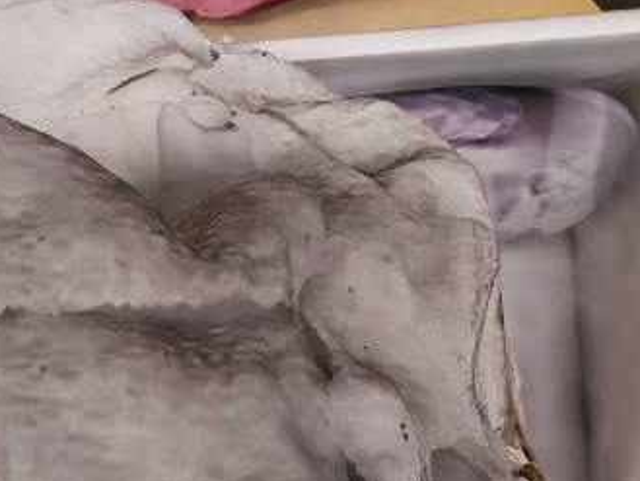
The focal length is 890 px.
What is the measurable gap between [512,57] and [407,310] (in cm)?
12.6

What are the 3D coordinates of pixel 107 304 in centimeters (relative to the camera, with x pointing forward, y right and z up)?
(13.1, -3.2, -1.0)

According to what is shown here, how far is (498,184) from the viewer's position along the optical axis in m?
0.328

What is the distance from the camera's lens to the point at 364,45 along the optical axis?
0.236 m

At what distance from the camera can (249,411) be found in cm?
12.4

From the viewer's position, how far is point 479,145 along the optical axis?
29.6cm

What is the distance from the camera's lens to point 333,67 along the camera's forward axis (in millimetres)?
246

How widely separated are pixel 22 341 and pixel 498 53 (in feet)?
0.559

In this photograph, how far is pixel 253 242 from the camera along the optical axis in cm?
13.7

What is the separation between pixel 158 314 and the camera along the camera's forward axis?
13.5 centimetres

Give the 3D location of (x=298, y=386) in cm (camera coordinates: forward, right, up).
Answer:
(13.2, -0.3, -2.1)

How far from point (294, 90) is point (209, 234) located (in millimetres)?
81

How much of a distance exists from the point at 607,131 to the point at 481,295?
6.45 inches

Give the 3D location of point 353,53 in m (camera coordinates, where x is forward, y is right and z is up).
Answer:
(0.236, 0.008, 0.049)

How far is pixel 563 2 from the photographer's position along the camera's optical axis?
1.341ft

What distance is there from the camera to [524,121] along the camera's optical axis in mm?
294
